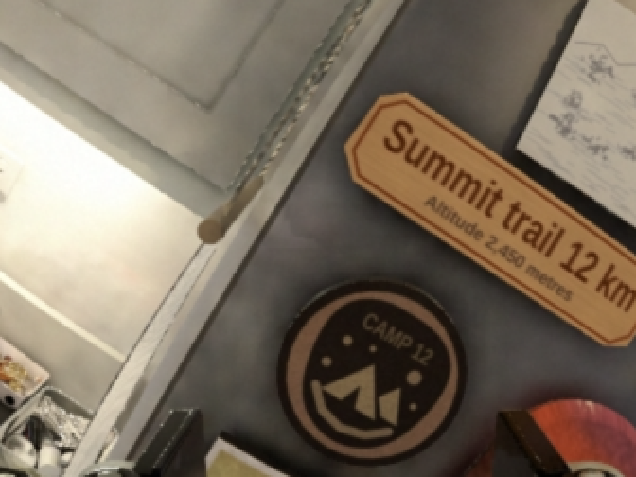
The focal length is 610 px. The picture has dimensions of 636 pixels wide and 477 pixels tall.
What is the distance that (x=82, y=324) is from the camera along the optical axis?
945 mm

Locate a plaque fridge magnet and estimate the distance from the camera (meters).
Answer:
[546,250], 0.178 meters

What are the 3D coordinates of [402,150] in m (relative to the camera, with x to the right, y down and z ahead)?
(0.025, -0.026, 0.177)

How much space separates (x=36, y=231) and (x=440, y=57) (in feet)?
2.898

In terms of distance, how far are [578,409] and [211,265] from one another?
79.6 centimetres

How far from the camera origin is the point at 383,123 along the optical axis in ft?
0.578

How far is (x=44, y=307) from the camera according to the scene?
92.1cm

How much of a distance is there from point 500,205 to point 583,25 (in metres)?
0.066

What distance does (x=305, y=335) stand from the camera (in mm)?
185

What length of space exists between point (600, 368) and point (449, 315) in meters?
0.058

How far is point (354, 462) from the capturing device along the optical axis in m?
0.188

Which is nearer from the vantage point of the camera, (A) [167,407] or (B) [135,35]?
(A) [167,407]

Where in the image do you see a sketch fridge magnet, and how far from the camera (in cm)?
[597,118], 17.7 cm

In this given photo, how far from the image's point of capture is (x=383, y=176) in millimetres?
178

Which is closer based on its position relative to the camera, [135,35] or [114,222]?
[135,35]

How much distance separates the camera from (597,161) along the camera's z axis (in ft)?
0.584

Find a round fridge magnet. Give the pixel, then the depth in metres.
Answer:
(345, 345), 0.184 metres

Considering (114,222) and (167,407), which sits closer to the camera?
(167,407)

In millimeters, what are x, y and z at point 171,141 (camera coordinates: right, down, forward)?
(-145, -94, 582)

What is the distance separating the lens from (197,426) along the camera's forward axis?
0.448 feet
